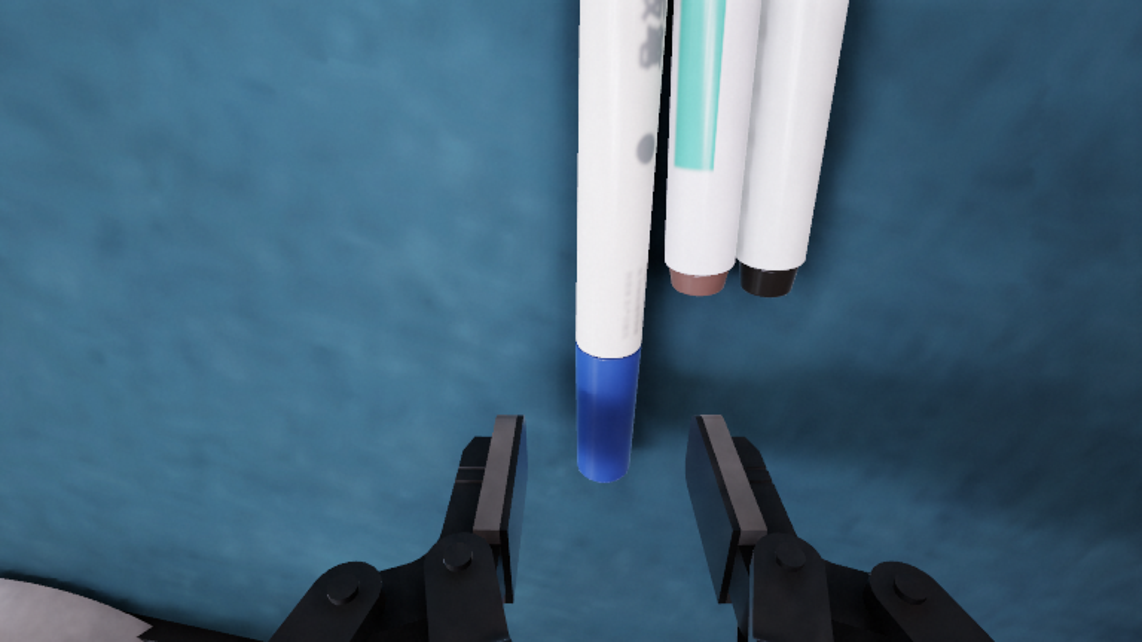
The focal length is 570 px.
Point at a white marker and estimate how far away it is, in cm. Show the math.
Pixel: (720, 73)
Edge pixels: (669, 145), (746, 148)
Size in pixels = sqrt((746 - 669)^2 + (148 - 145)^2) = 77 px
Real size ≈ 1.6 cm
Distance from the camera = focal length * real size / size in pixels = 570 * 1.6 / 77 = 11.8 cm
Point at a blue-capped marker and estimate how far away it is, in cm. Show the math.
Pixel: (620, 100)
Edge pixels: (578, 177), (654, 179)
Size in pixels = sqrt((654 - 578)^2 + (179 - 177)^2) = 76 px
Real size ≈ 1.6 cm
Distance from the camera = focal length * real size / size in pixels = 570 * 1.6 / 76 = 12.0 cm
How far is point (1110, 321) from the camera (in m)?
0.155
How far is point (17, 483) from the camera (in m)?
0.184
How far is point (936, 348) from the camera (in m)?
0.159
